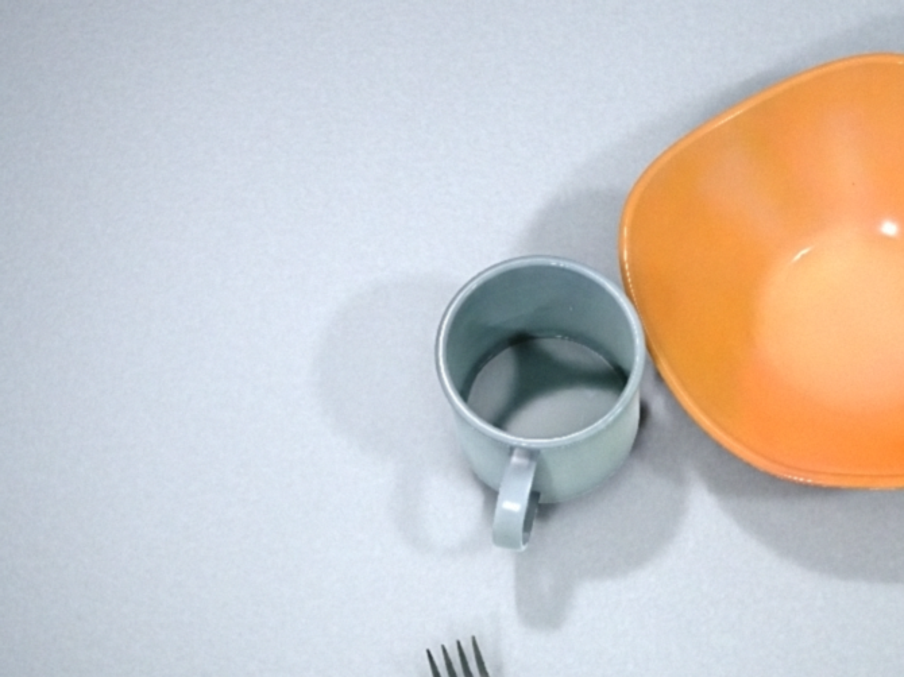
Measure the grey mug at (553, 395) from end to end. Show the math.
True span ≈ 11.1 cm
Endpoints: (508, 259), (586, 492)
Span in the image = sqrt((586 - 508)^2 + (492 - 259)^2) = 246 px
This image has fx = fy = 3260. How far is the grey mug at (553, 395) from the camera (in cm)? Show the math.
Depth = focal length * true span / span in the image = 3260 * 11.1 / 246 = 147.1 cm
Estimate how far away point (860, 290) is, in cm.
146.4
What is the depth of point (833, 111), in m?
1.45
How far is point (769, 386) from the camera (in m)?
1.44
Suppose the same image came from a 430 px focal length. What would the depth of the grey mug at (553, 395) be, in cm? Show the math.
Depth = focal length * true span / span in the image = 430 * 11.1 / 246 = 19.4 cm
